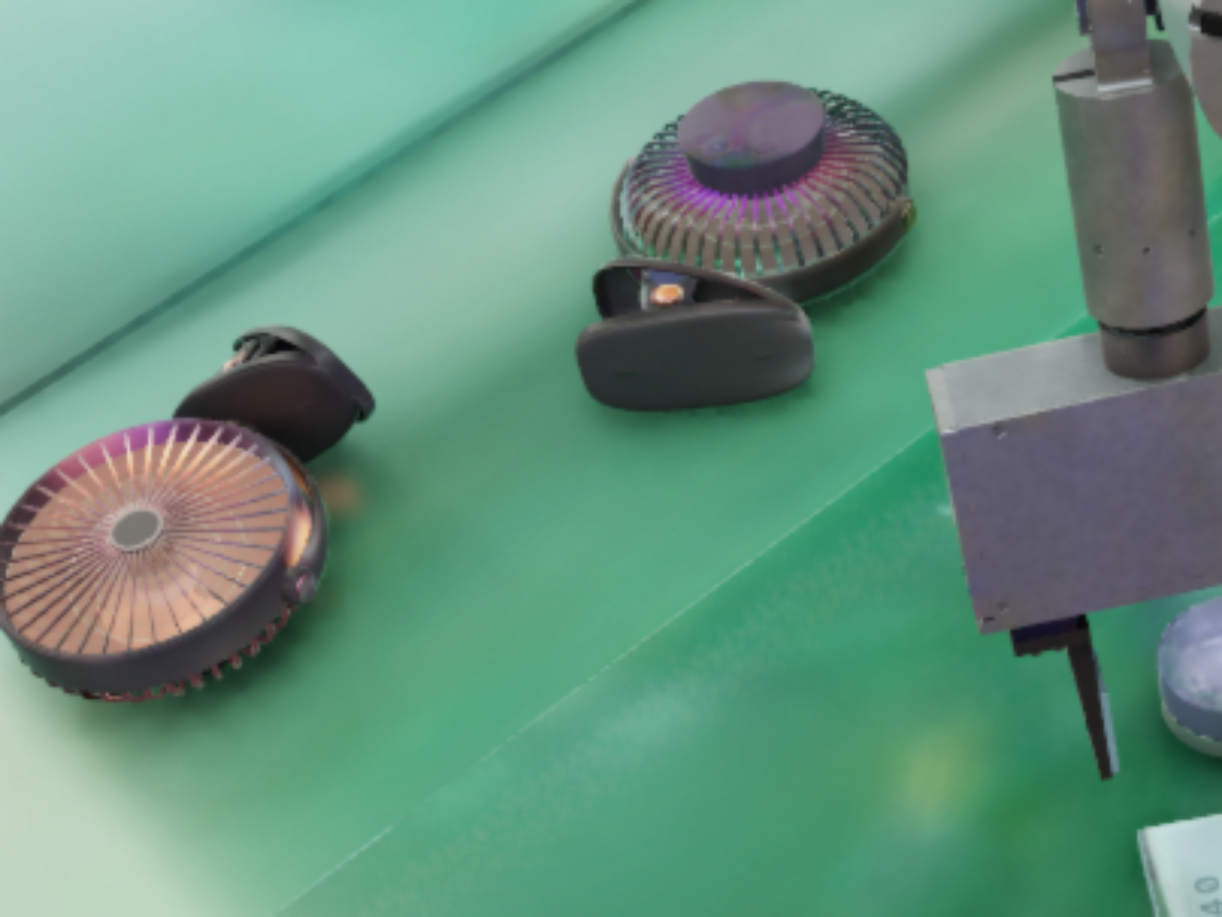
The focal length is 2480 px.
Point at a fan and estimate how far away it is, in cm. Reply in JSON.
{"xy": [158, 564], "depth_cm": 112.3}
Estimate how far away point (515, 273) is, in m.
1.30
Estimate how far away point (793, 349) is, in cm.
118.3
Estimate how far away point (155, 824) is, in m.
1.10
